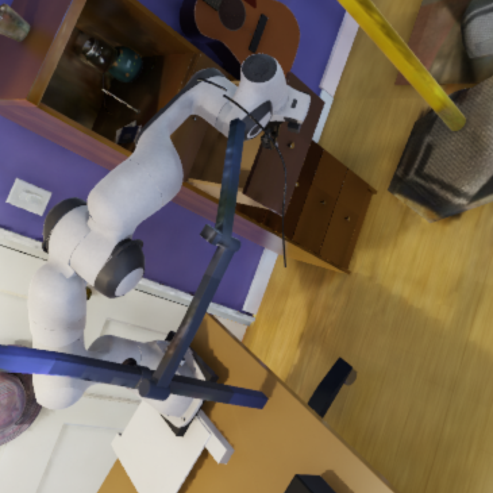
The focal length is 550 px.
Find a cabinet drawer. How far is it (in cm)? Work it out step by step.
Location: (342, 230)
Edges: (329, 261), (358, 175)
Apparent size = √((358 − 329)² + (261 − 175)²) = 91 px
Actual size ≈ 35.7 cm
Depth = focal length × actual size ÷ apparent size = 550 × 35.7 ÷ 91 = 215.8 cm
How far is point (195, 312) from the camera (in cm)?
89.9
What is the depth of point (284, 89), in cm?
113.2
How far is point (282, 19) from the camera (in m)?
2.122
